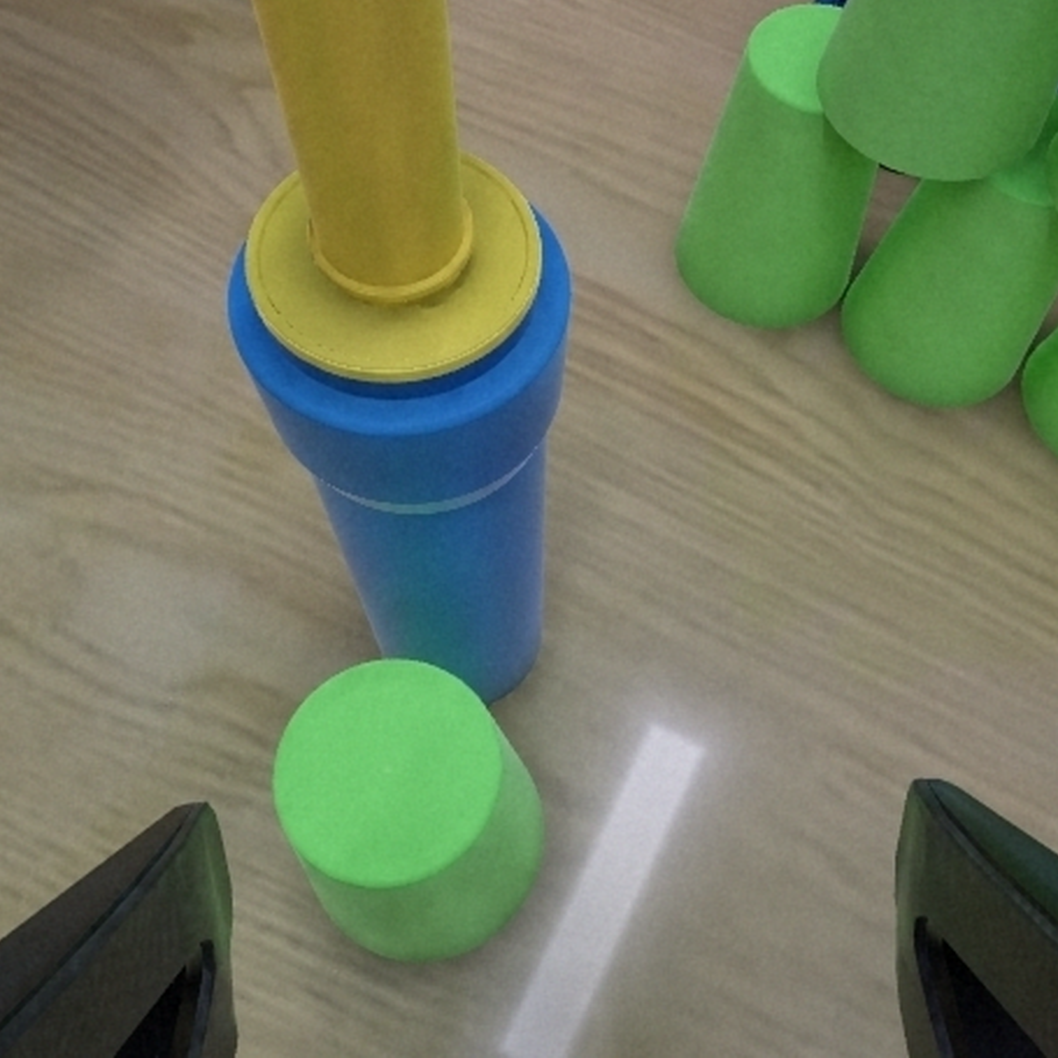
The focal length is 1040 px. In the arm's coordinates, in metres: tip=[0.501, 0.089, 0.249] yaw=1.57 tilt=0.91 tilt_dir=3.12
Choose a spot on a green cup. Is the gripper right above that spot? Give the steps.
Green cup: pixel (391, 763)
Spot straight below the gripper: (539, 946)
Offset right in the picture ≈ -0.029 m
Offset up in the picture ≈ 0.029 m
Picture right, in the arm's axes = (cos(yaw), sin(yaw)) = (cos(1.57), sin(1.57)) = (0.001, 1.000)
Picture up, in the arm's axes = (-sin(yaw), cos(yaw)) = (-1.000, 0.001)
Move = offset right · picture right + offset up · picture up = -0.029 · (0.001, 1.000) + 0.029 · (-1.000, 0.001) = (-0.029, -0.029) m
New position = tip + move = (0.501, 0.089) + (-0.029, -0.029) = (0.472, 0.060) m
Distance to move = √((-0.029)² + (-0.029)²) = 0.041 m
Lined up (within 0.02 m)? 0.041 ≥ 0.02, so no
